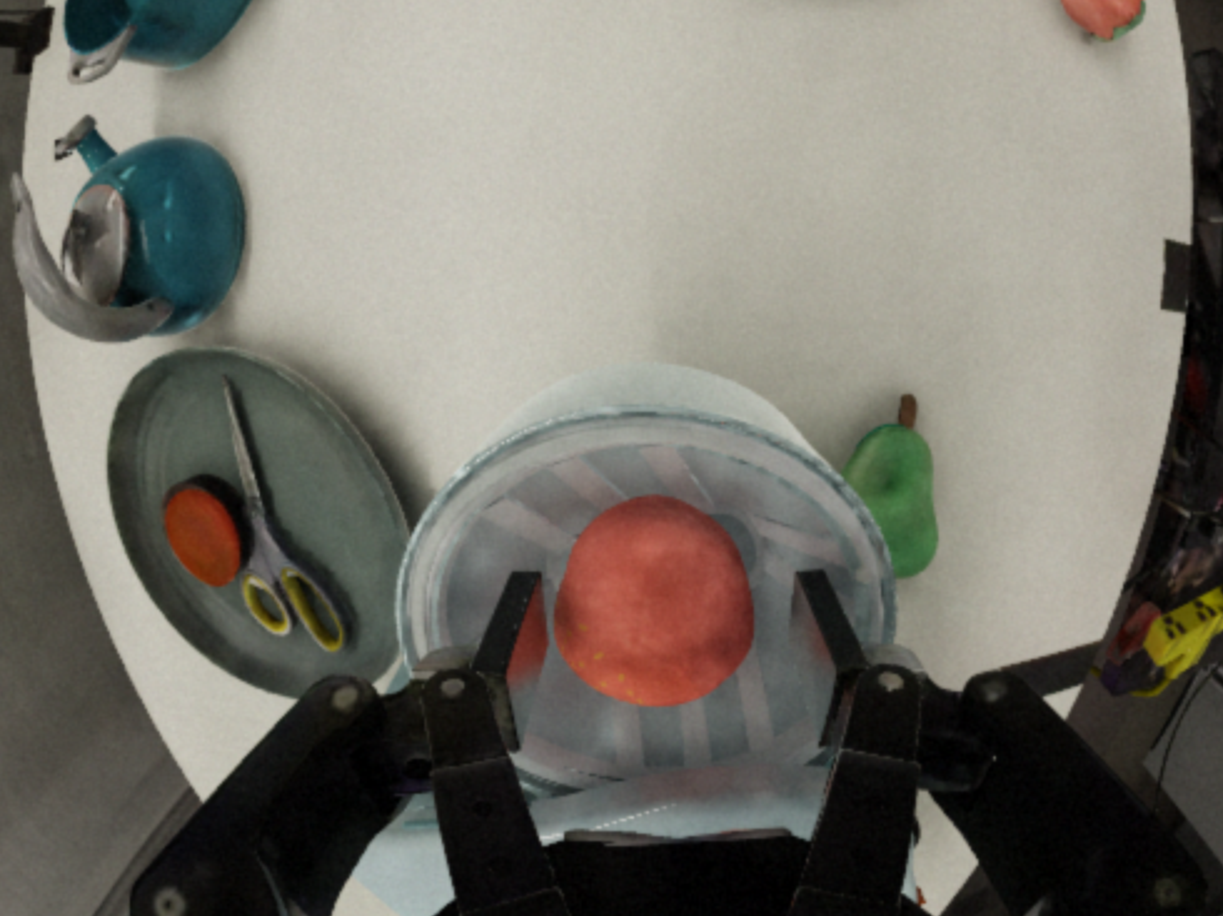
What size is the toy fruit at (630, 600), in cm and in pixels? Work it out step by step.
True size ≈ 4.7 cm
Endpoints: (557, 600), (751, 600)
Size in the image = 751 - 557 = 194 px
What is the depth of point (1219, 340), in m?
0.29
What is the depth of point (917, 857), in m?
0.44
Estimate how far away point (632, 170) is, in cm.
27.0
